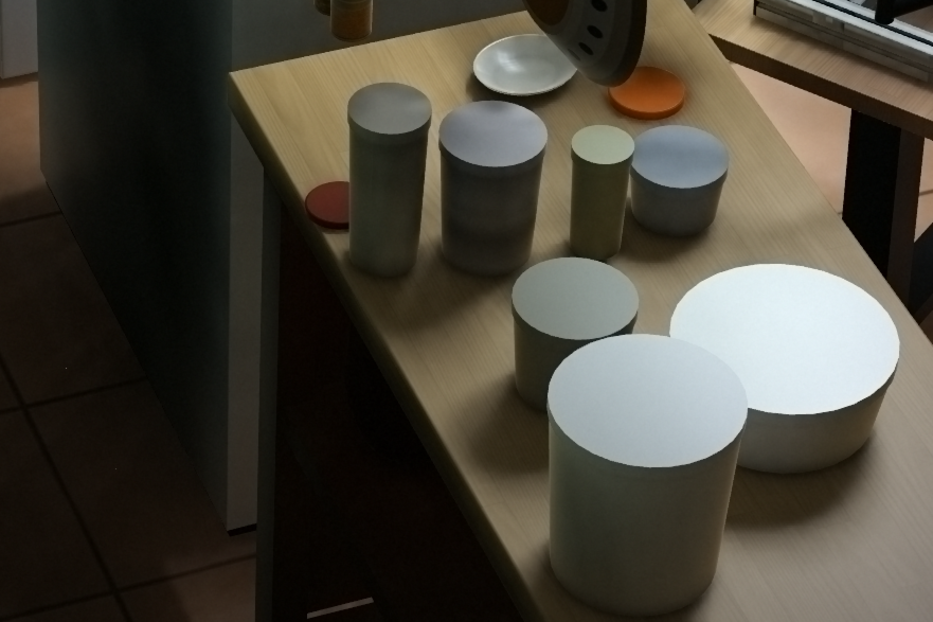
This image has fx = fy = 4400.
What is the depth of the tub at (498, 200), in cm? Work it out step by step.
Real size ~ 17.9 cm
Edges: (492, 100), (492, 276)
Apparent size = 276 - 100 = 176 px
Depth = focal length * real size / apparent size = 4400 * 17.9 / 176 = 447.5 cm
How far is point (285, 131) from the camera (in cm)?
465.0
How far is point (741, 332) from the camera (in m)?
4.28
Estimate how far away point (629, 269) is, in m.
4.49
